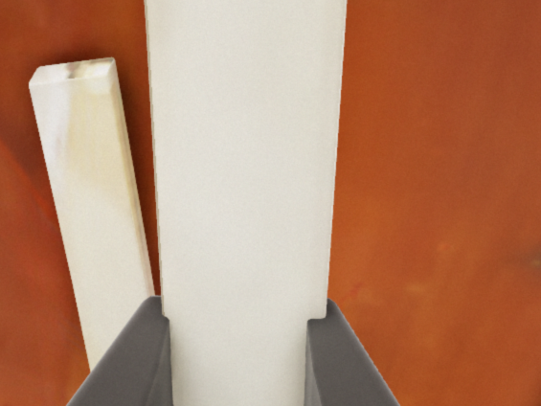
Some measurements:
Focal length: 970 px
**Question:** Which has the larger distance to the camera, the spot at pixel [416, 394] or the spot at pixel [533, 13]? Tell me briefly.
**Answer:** the spot at pixel [416, 394]

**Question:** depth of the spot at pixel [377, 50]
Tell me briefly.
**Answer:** The spot at pixel [377, 50] sits about 160 mm away.

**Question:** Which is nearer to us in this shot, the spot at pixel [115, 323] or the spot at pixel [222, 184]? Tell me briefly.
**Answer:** The spot at pixel [222, 184], it seems.

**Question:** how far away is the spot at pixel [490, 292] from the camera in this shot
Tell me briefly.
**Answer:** 191 mm or so.

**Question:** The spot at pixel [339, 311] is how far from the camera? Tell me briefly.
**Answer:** 103 mm or so.

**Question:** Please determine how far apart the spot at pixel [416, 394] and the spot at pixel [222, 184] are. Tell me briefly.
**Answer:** About 133 mm apart.

